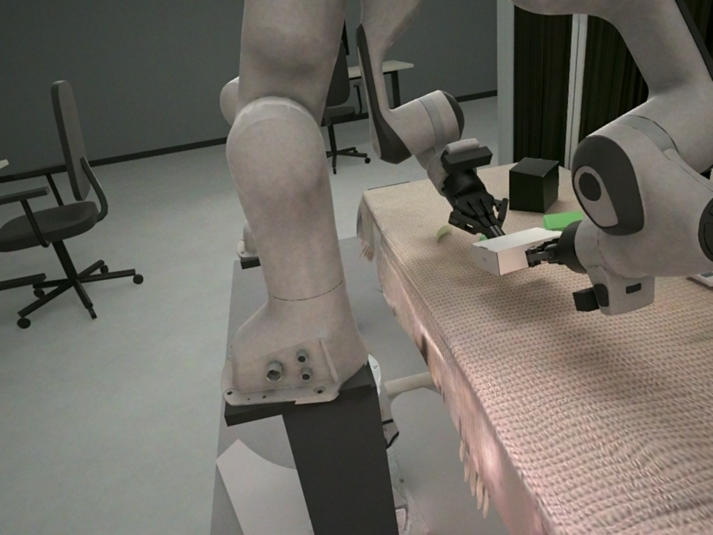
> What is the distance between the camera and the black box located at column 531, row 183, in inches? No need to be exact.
about 45 in
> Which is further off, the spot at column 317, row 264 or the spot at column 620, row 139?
the spot at column 317, row 264
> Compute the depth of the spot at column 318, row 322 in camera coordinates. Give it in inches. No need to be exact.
about 26 in
